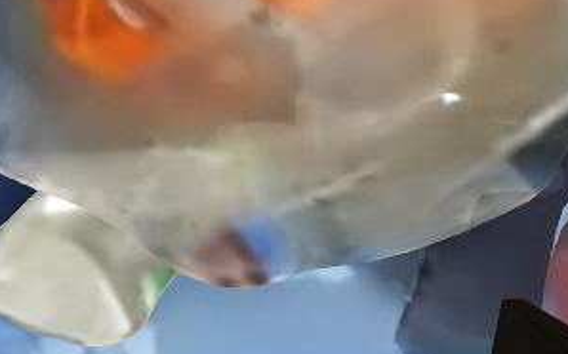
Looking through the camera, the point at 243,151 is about eighteen centimetres away.
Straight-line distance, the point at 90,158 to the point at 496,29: ten centimetres.
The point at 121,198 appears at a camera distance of eighteen centimetres.
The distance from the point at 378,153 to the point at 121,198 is six centimetres.
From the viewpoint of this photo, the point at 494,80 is seventeen centimetres away.
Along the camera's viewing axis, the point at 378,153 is seventeen centimetres out.
